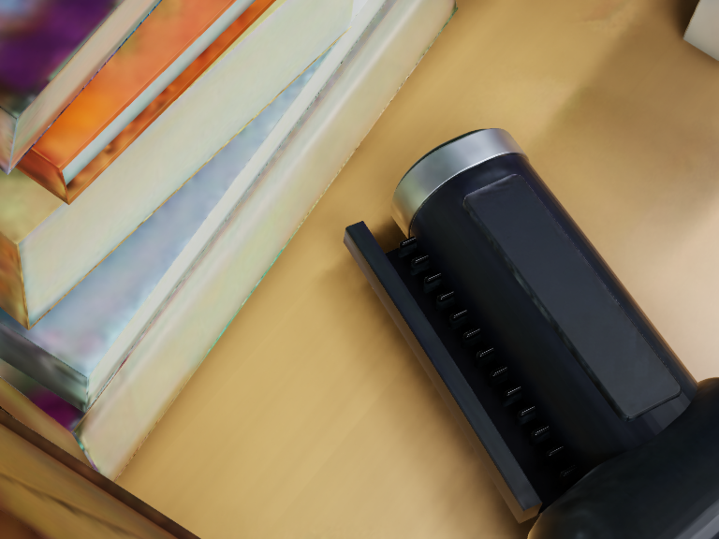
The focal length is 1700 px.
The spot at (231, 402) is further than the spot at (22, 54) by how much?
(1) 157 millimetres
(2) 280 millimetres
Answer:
(1) 157 millimetres
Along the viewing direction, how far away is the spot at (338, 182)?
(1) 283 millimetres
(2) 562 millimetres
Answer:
(2) 562 millimetres
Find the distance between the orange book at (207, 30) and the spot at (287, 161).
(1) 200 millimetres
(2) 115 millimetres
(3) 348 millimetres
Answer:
(2) 115 millimetres
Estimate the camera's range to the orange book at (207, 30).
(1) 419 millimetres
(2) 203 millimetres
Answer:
(1) 419 millimetres
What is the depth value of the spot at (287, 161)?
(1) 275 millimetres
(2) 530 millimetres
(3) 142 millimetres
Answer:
(2) 530 millimetres
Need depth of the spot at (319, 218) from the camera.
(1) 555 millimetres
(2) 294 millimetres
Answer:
(1) 555 millimetres
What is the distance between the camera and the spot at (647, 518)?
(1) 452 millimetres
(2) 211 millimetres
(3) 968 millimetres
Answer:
(1) 452 millimetres
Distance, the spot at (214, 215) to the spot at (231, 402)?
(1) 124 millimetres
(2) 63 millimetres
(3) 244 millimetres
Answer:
(2) 63 millimetres
